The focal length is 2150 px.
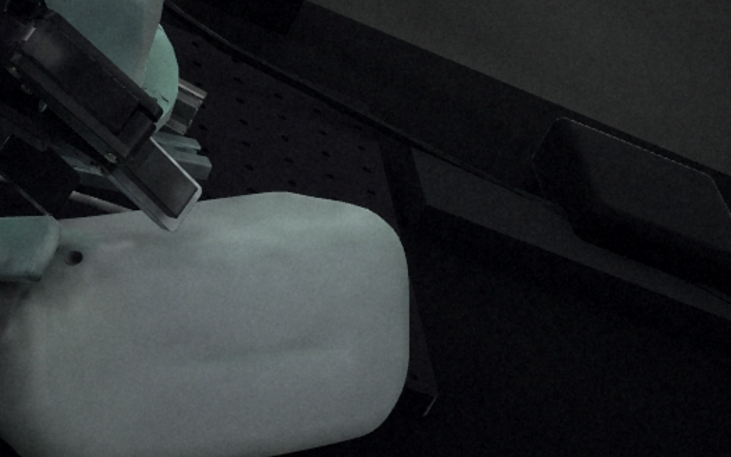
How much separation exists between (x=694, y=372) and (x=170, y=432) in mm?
472

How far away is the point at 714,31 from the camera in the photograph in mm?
2570

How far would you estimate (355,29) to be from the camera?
141.6 centimetres

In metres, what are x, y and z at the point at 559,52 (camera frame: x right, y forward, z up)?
(0.235, 2.613, 0.214)

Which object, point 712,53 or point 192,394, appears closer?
point 192,394

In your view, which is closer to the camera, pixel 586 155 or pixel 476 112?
pixel 586 155

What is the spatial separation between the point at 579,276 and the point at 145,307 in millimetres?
462

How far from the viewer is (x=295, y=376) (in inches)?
33.65

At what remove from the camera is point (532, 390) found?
1.106 m

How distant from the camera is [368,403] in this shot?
0.885 m

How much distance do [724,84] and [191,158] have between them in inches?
64.07

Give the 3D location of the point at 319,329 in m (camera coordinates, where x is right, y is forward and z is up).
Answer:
(-0.018, 0.860, -0.040)

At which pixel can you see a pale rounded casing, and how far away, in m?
[197, 316], 0.824 m

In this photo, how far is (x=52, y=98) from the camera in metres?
0.746

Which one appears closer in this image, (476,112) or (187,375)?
(187,375)

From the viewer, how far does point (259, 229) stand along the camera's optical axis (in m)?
0.848

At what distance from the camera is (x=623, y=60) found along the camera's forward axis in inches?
102.48

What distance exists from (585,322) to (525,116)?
0.853ft
